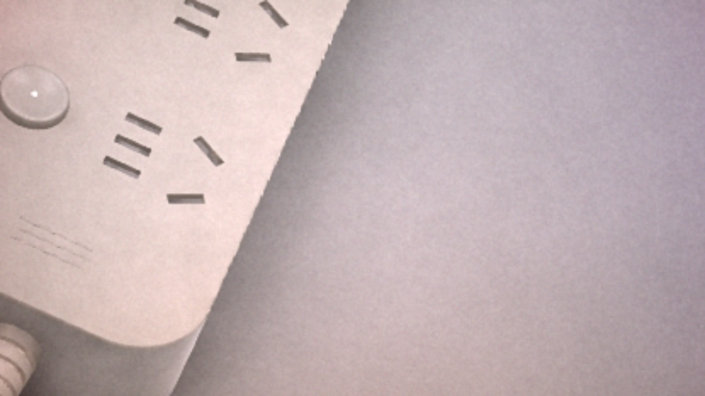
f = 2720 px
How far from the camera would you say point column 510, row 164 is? Roughly 621 millimetres.
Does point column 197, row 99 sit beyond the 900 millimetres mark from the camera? Nope.
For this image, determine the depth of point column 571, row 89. Roughly 640 millimetres.
